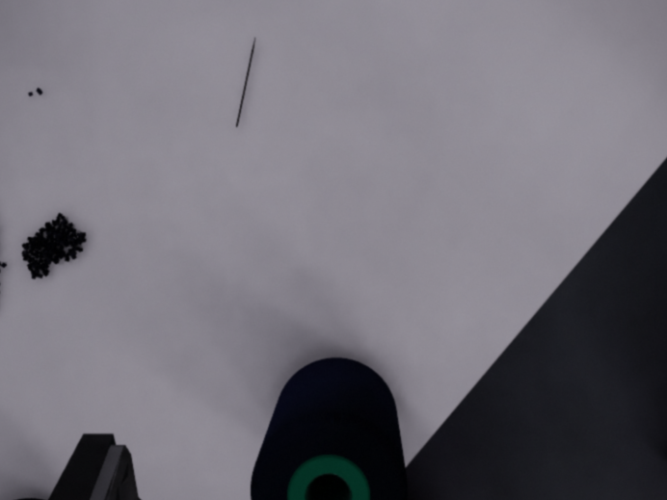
Q: If I'm looking through this camera, how far away is the navy thread cone located at column 335, row 445?
A: 24.9 centimeters
Q: If I'm looking through this camera, how far away is pixel column 443, row 444?
A: 106.5 centimeters
Q: If I'm looking through this camera, how far away is pixel column 537, row 285?
A: 36.2 centimeters
Q: If I'm looking through this camera, how far away is pixel column 509, row 159?
A: 36.2 centimeters
